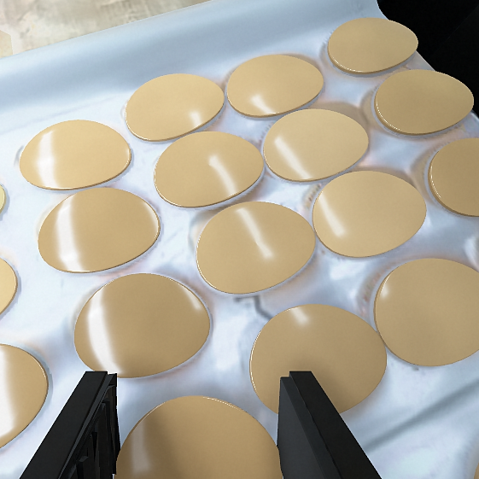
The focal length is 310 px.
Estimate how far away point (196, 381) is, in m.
0.11
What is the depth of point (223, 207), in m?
0.13
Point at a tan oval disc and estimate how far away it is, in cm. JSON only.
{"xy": [177, 118], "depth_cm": 14.4}
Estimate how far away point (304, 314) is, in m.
0.11
